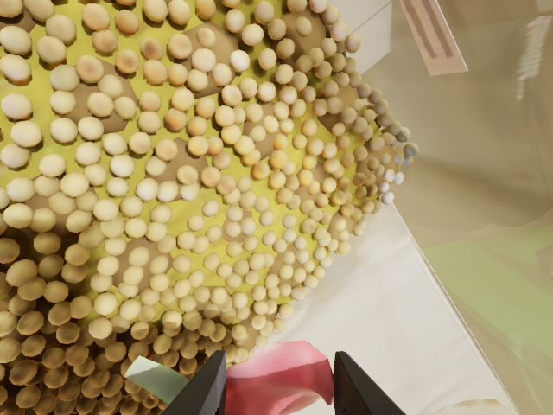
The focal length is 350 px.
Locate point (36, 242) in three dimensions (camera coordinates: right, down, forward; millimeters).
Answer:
(-83, 12, 120)

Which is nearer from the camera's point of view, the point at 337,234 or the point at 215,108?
the point at 215,108

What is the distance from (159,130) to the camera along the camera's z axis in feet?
0.438

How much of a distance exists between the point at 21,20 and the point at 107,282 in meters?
0.093

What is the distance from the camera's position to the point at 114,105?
12.1cm

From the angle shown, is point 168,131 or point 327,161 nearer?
point 168,131

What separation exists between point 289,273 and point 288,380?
0.083 meters

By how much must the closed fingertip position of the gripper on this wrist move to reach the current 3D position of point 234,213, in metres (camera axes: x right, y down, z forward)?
(-0.020, -0.045, 0.052)

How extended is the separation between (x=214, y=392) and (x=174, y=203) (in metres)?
0.082

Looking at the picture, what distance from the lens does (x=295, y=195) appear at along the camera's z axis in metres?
0.175

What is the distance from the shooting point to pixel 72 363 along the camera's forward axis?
135 millimetres

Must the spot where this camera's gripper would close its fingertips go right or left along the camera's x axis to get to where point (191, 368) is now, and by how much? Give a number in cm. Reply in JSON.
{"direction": "left", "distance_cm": 4.3}

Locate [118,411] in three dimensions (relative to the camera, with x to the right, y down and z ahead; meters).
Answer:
(-0.081, 0.105, 0.177)

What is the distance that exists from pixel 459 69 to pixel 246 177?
91 mm

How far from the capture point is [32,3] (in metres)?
0.105

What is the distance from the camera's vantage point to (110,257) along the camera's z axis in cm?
13.2

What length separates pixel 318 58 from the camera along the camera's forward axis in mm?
155

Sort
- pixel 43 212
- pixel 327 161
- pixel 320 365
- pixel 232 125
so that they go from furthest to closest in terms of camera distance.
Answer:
pixel 327 161 > pixel 232 125 > pixel 43 212 > pixel 320 365

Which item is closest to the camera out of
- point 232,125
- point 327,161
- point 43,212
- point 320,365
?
point 320,365

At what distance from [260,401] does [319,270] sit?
9.9cm

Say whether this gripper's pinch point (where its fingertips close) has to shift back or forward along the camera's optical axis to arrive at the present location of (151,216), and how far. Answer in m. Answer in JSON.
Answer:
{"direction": "forward", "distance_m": 0.033}

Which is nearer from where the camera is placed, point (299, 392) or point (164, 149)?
point (299, 392)

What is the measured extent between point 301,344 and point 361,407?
0.085 ft

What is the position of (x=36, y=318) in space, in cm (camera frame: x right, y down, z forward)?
(-8.7, 4.0, 12.5)

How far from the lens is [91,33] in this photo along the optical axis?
0.118m

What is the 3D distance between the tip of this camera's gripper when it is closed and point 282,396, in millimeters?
11

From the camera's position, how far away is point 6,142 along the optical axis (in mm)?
116
